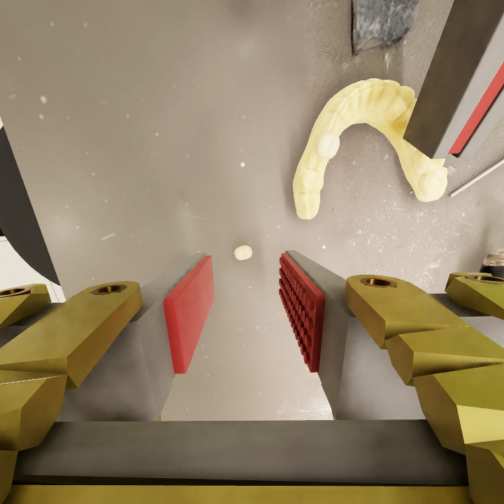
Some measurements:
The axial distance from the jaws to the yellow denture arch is 0.8 centimetres.
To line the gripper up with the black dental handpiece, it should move 12.7 centimetres to the right and 0.6 centimetres up.
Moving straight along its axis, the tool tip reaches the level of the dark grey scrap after 2.2 centimetres.
